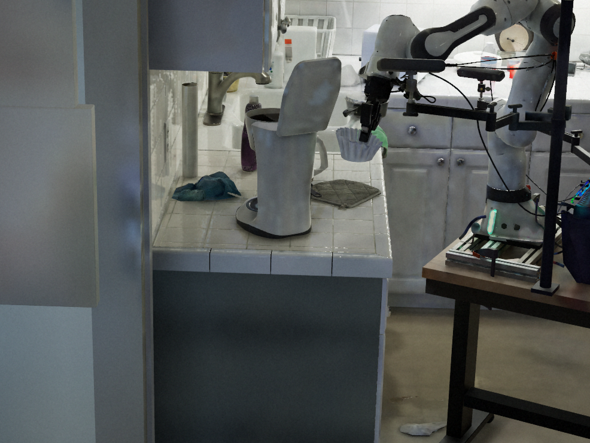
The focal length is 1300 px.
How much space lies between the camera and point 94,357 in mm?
3309

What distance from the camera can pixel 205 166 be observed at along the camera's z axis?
13.112 feet

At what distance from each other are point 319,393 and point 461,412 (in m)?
0.809

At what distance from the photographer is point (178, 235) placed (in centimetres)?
342.2

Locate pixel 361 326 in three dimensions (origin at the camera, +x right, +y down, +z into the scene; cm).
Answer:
(17.3, 27.2, 337.6)

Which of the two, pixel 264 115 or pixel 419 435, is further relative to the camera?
pixel 419 435

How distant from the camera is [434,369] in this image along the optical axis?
4780mm

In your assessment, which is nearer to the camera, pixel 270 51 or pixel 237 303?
pixel 270 51

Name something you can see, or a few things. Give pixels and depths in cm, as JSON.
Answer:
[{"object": "white coffee maker", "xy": [289, 164], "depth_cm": 334.5}, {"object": "white coffee filter", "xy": [347, 150], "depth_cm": 339.8}]

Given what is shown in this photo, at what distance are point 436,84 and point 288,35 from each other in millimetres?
613

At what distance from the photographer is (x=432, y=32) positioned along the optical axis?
3.415 metres

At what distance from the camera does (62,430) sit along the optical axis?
11.095 feet

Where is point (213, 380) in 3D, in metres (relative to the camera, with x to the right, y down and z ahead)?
(-0.216, 0.420, 3.440)

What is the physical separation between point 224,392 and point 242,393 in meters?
0.046

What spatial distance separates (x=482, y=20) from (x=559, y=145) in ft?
1.294

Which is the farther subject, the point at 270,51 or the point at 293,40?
the point at 293,40

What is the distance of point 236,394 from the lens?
3452mm

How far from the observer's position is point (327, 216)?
11.789 ft
